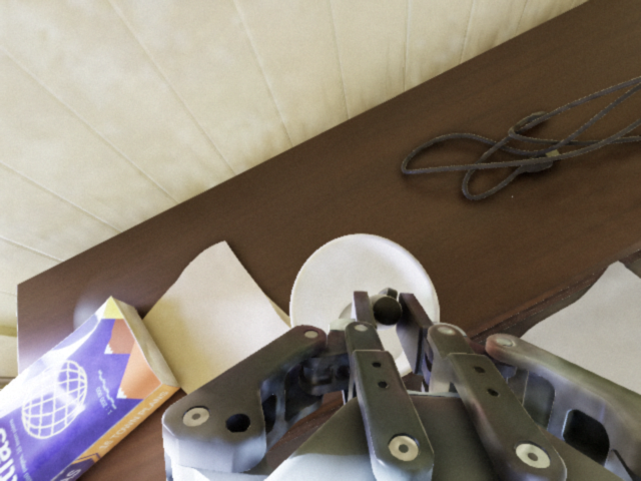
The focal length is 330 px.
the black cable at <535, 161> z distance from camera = 30.0 centimeters.
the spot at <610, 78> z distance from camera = 36.0 centimeters.
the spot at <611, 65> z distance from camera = 36.7 centimeters.
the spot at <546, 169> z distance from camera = 33.2 centimeters.
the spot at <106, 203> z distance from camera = 38.5 centimeters.
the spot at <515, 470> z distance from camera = 6.2 centimeters.
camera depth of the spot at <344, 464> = 6.8 centimeters.
